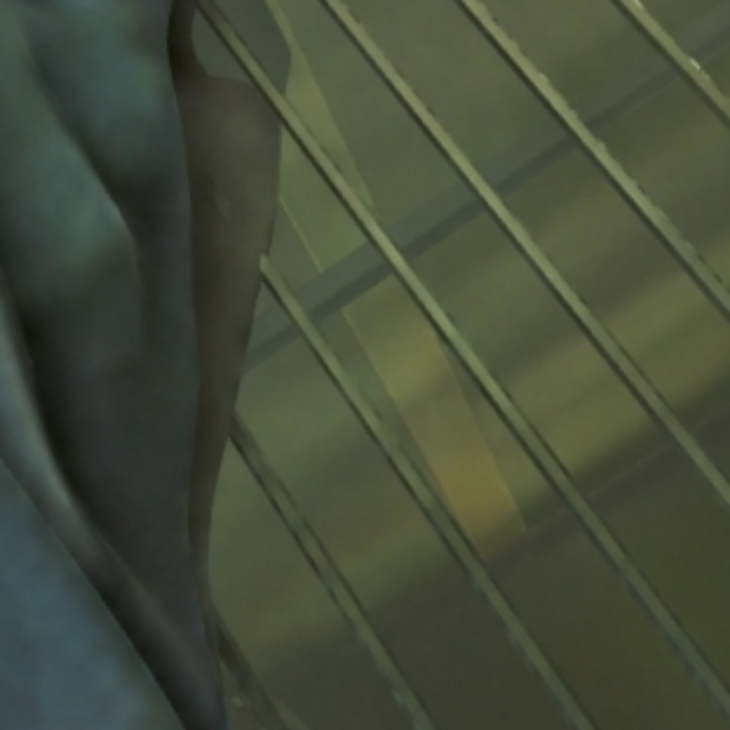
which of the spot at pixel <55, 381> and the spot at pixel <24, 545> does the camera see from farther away the spot at pixel <55, 381>
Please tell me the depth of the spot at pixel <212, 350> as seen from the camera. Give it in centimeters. 23 cm
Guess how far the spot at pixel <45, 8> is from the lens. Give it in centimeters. 23 cm
